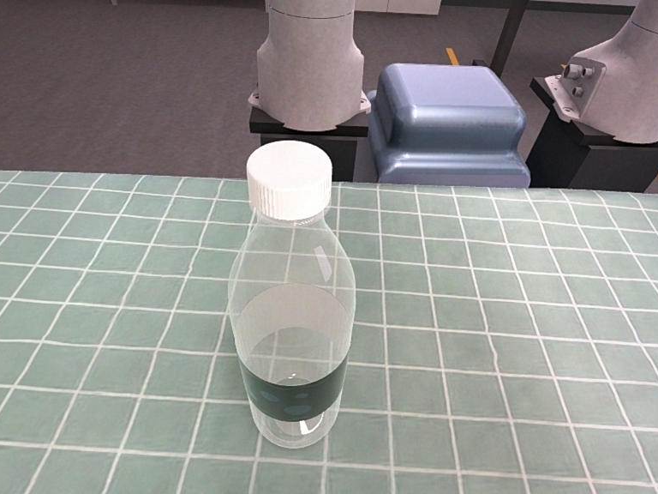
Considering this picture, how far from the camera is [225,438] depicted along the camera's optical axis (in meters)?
0.28

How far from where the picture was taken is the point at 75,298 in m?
0.36

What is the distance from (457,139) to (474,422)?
46.0 cm

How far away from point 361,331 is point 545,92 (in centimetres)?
59.9

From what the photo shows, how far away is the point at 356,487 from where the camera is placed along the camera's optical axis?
266 mm

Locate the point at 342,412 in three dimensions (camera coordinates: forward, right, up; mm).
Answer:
(301, 10, -127)

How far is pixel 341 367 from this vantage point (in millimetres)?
212

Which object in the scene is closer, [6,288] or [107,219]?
[6,288]

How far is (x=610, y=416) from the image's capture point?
0.31 meters

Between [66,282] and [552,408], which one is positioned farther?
[66,282]

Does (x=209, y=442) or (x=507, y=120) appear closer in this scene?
(x=209, y=442)

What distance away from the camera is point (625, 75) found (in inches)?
21.68

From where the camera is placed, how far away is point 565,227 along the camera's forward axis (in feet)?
1.49

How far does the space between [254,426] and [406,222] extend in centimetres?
26.7

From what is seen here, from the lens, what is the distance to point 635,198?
0.50 m

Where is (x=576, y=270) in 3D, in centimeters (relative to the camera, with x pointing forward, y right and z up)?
(41.1, 26.3, -2.5)

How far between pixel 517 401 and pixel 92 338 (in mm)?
352

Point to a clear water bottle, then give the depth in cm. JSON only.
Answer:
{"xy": [302, 294], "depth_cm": 15.9}
